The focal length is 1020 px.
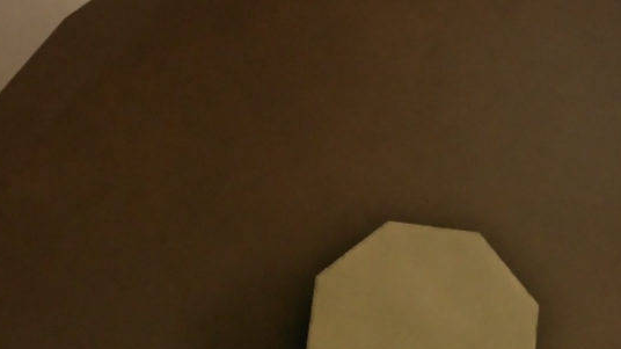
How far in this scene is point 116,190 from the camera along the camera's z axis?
0.12 meters

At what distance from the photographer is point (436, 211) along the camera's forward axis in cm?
11.4

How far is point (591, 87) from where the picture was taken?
0.12 m

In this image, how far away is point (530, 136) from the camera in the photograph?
116mm

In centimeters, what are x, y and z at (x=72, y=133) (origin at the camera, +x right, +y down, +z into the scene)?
(-2.7, -0.5, 11.7)

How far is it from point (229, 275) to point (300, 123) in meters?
0.02

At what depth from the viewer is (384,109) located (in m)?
0.12

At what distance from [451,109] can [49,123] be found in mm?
46

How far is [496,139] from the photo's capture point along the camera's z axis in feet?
0.38

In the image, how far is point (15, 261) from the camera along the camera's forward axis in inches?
4.46

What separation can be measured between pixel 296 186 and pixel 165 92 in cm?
1.9

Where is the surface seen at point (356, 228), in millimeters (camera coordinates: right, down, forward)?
(5, 6, 113)

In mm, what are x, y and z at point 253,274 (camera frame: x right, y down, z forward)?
(-6, 11, 112)

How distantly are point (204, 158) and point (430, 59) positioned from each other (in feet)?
0.09

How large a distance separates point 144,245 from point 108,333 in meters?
0.01

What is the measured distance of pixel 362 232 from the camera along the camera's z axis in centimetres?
11.3

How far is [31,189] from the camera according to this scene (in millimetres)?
115
